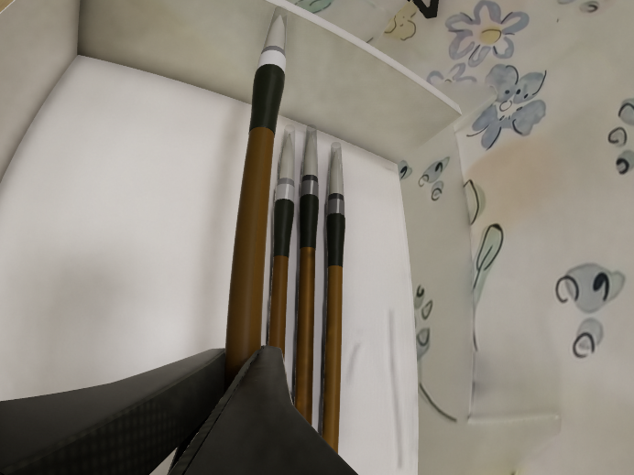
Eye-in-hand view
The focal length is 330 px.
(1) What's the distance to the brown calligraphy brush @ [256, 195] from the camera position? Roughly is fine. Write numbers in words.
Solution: eight centimetres
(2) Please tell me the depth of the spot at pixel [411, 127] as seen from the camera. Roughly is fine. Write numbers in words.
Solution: twenty centimetres
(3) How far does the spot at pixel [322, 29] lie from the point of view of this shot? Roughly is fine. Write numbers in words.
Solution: fourteen centimetres
